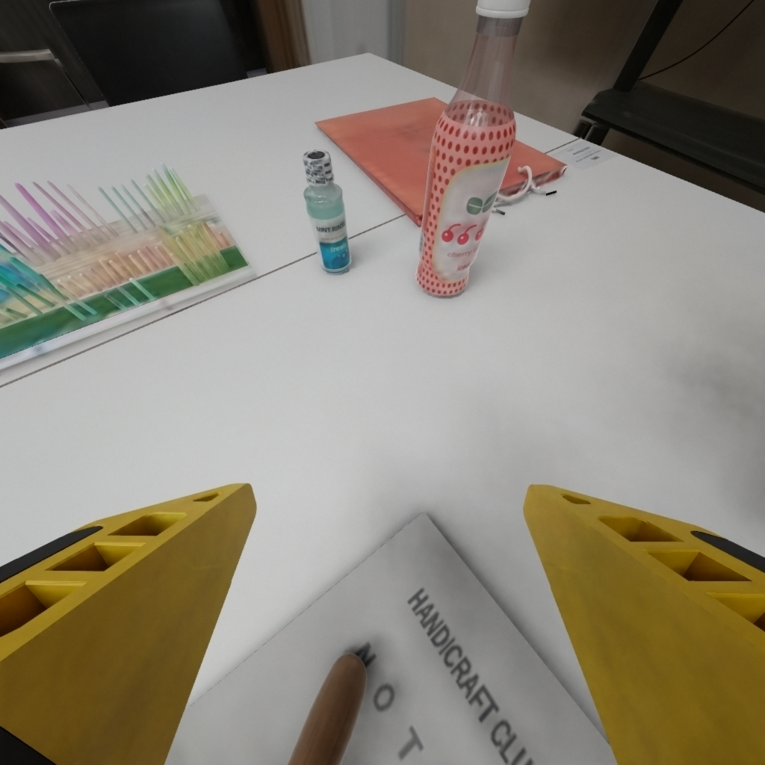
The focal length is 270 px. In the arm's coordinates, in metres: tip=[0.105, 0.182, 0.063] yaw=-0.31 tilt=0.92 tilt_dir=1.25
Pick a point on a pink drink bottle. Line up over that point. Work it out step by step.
Pink drink bottle: pixel (482, 104)
Spot straight below the gripper: (384, 514)
Offset right in the picture ~ 0.064 m
Offset up in the picture ~ 0.241 m
Picture right, in the arm's axes = (cos(yaw), sin(yaw)) = (cos(-0.31), sin(-0.31)) = (0.952, -0.305)
Picture up, in the arm's axes = (-sin(yaw), cos(yaw)) = (0.305, 0.952)
Move = offset right * picture right + offset up * picture up = 0.064 * (0.952, -0.305) + 0.241 * (0.305, 0.952) = (0.134, 0.210) m
New position = tip + move = (0.105, 0.182) + (0.134, 0.210) = (0.239, 0.392) m
Distance to move = sqrt(0.134**2 + 0.210**2) = 0.249 m
Already lined up (within 0.02 m)? 0.249 >= 0.02, so no
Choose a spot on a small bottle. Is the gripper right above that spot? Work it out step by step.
Small bottle: pixel (334, 250)
Spot straight below the gripper: (384, 514)
Offset right in the picture ~ -0.060 m
Offset up in the picture ~ 0.274 m
Picture right, in the arm's axes = (cos(yaw), sin(yaw)) = (cos(-0.31), sin(-0.31)) = (0.952, -0.305)
Picture up, in the arm's axes = (-sin(yaw), cos(yaw)) = (0.305, 0.952)
Move = offset right * picture right + offset up * picture up = -0.060 * (0.952, -0.305) + 0.274 * (0.305, 0.952) = (0.026, 0.279) m
New position = tip + move = (0.105, 0.182) + (0.026, 0.279) = (0.131, 0.461) m
Distance to move = sqrt(0.026**2 + 0.279**2) = 0.280 m
Lined up (within 0.02 m)? 0.280 >= 0.02, so no
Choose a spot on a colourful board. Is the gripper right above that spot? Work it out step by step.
Colourful board: pixel (163, 267)
Spot straight below the gripper: (384, 514)
Offset right in the picture ~ -0.279 m
Offset up in the picture ~ 0.276 m
Picture right, in the arm's axes = (cos(yaw), sin(yaw)) = (cos(-0.31), sin(-0.31)) = (0.952, -0.305)
Picture up, in the arm's axes = (-sin(yaw), cos(yaw)) = (0.305, 0.952)
Move = offset right * picture right + offset up * picture up = -0.279 * (0.952, -0.305) + 0.276 * (0.305, 0.952) = (-0.181, 0.348) m
New position = tip + move = (0.105, 0.182) + (-0.181, 0.348) = (-0.076, 0.530) m
Distance to move = sqrt((-0.181)**2 + 0.348**2) = 0.392 m
Lined up (within 0.02 m)? 0.392 >= 0.02, so no
